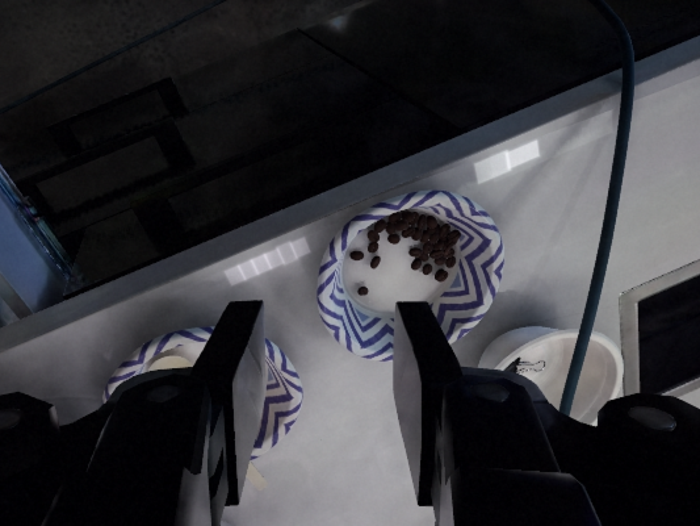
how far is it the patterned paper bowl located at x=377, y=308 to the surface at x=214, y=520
40.0 centimetres

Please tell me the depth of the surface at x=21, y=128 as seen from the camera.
110.9 centimetres

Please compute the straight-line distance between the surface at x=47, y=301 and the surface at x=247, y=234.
21.1 centimetres

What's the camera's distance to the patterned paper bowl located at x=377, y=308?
47.4 centimetres

